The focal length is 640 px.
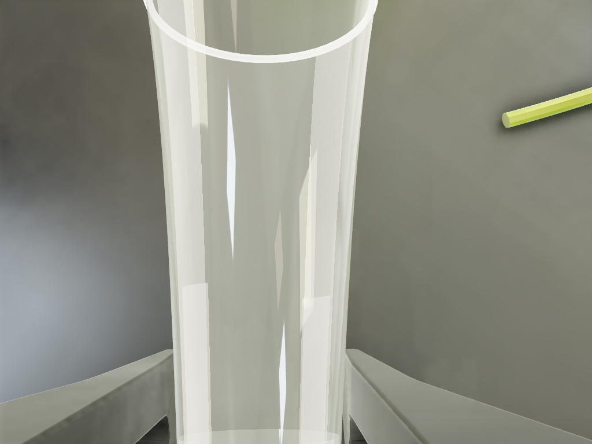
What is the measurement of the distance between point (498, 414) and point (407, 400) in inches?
0.44

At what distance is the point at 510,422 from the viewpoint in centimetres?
6.7

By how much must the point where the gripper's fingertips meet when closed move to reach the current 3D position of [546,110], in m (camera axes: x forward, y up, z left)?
(0.097, 0.070, -0.094)

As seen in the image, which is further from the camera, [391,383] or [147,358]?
[147,358]

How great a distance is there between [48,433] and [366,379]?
4.5 cm

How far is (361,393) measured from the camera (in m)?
0.097

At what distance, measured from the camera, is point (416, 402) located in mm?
77

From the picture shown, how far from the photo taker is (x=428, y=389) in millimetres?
84

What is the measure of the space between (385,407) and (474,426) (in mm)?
15

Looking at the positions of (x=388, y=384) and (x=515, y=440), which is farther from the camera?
(x=388, y=384)

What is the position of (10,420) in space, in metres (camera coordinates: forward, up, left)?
(0.068, -0.021, 0.030)

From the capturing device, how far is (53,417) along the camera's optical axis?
69 mm

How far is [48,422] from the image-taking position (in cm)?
6.7

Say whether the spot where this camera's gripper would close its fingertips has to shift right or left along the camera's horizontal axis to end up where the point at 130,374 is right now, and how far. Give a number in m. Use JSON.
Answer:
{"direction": "left", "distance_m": 0.018}

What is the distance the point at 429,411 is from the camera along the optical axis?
0.072 m

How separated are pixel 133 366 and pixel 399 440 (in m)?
0.049

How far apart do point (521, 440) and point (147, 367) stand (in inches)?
2.42

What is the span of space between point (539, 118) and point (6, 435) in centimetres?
20.7

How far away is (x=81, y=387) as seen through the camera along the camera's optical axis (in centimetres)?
8.5

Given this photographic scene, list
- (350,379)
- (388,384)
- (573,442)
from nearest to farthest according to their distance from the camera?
1. (573,442)
2. (388,384)
3. (350,379)

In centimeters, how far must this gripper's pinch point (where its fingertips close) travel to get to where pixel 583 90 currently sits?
16.6

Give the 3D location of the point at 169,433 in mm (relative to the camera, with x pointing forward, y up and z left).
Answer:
(113, -38, 23)

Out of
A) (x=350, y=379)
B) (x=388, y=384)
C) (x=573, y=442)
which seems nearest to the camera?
(x=573, y=442)

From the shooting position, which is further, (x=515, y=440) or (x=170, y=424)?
(x=170, y=424)

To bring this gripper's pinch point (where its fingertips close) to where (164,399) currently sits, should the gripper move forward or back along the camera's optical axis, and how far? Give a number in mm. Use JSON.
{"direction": "back", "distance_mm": 18}

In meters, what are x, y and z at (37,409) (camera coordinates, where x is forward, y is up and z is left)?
(0.073, -0.021, 0.030)

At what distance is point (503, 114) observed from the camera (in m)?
0.225
